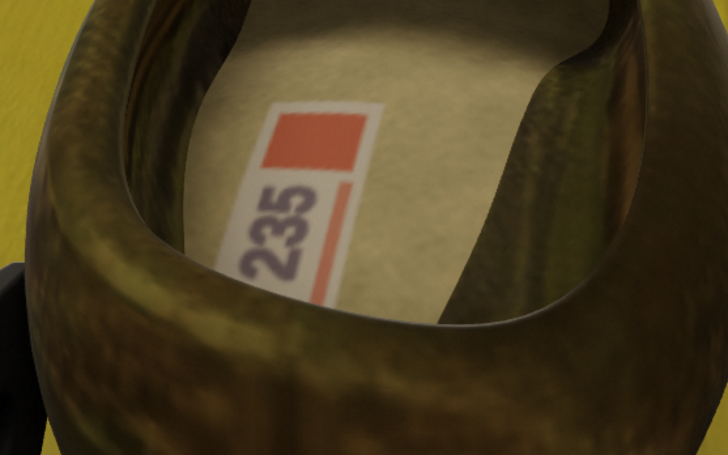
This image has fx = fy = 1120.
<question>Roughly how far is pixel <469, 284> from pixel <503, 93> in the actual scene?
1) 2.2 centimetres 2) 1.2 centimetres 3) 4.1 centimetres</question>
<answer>3</answer>
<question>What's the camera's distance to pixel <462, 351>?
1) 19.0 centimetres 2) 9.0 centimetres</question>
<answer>2</answer>
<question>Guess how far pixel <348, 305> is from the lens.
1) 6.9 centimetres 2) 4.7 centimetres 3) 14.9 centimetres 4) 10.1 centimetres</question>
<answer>3</answer>
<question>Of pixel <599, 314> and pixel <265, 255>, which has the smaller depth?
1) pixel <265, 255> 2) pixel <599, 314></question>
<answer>2</answer>
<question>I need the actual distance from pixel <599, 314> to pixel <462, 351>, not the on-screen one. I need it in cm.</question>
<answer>1.6 centimetres.</answer>
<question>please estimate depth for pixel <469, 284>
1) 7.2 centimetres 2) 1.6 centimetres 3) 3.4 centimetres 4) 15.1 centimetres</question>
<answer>4</answer>
